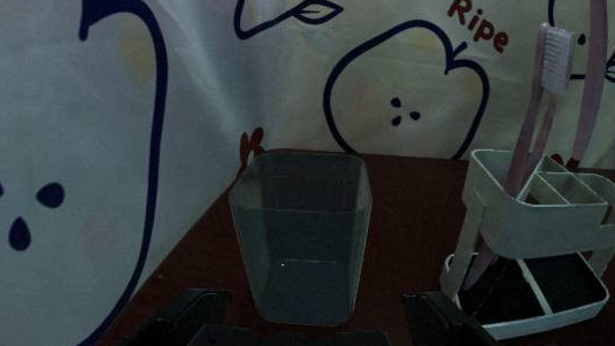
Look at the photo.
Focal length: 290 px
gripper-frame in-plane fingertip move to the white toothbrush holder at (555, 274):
right 8.2 inches, then down 1.5 inches
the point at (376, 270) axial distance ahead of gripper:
4.3 inches
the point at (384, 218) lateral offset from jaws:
right 2.7 inches
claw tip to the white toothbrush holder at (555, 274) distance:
8.7 inches
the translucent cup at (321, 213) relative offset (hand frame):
right 0.2 inches, then up 1.6 inches, then forward 0.4 inches
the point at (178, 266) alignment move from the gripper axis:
left 4.9 inches, then down 1.1 inches
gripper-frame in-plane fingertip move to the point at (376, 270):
right 1.9 inches, then down 1.0 inches
